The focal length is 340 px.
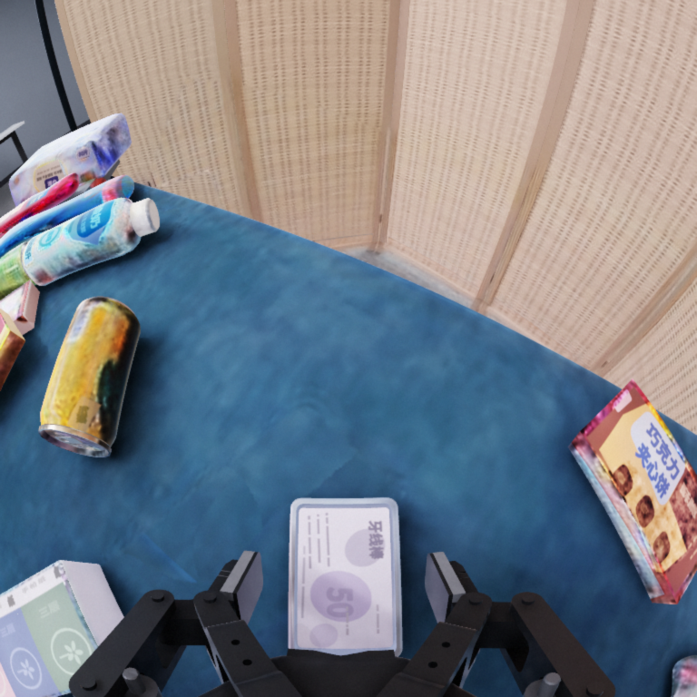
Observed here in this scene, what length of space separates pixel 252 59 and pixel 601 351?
1.441m

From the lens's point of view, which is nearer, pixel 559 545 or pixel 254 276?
pixel 559 545

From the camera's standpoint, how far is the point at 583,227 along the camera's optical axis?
2.542 ft

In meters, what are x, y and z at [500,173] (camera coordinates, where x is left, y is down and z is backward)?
(-0.451, -0.518, -0.864)

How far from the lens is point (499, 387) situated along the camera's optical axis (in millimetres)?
233

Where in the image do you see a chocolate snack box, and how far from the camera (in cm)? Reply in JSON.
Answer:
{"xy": [617, 472], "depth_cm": 15.4}

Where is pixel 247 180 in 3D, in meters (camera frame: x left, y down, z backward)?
(0.355, -0.591, -1.076)

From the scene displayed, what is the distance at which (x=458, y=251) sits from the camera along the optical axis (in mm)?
1188

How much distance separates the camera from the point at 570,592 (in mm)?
149

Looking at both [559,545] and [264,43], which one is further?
[264,43]

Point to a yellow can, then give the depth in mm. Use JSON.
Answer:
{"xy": [95, 328], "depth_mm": 196}

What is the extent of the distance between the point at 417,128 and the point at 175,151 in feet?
2.720

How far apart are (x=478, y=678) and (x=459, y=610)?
119 millimetres

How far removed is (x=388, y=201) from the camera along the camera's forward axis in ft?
4.105

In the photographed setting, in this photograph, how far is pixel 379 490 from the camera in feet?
0.642

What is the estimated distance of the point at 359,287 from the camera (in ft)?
0.938

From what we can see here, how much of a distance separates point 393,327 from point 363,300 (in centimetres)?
3.5

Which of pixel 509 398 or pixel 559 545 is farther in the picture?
pixel 509 398

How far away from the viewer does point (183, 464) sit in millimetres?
202

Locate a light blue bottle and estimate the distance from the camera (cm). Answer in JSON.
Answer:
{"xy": [79, 241], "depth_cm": 27.4}
